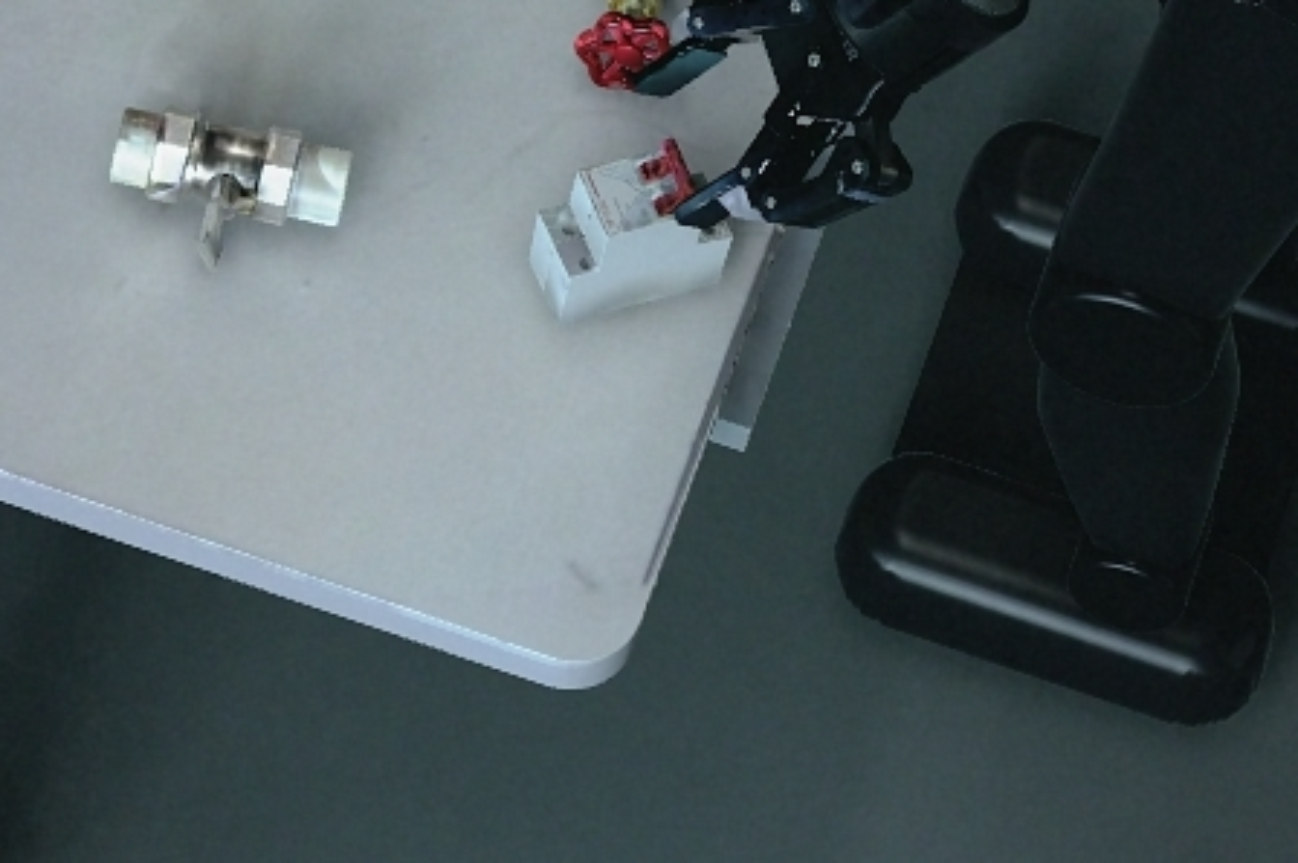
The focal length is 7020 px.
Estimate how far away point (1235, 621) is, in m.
3.712
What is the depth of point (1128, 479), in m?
3.565
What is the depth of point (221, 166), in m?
2.932
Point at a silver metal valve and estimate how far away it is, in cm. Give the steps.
Position in the image: (288, 189)
Edges: (110, 169), (338, 216)
Apparent span = √((338 − 110)² + (216 − 169)²) = 233 px
Actual span ≈ 9.7 cm
Distance from the camera = focal length × actual span ÷ apparent span = 7020 × 9.7 ÷ 233 = 292.2 cm
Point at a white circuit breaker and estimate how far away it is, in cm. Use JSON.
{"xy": [644, 259], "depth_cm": 293.6}
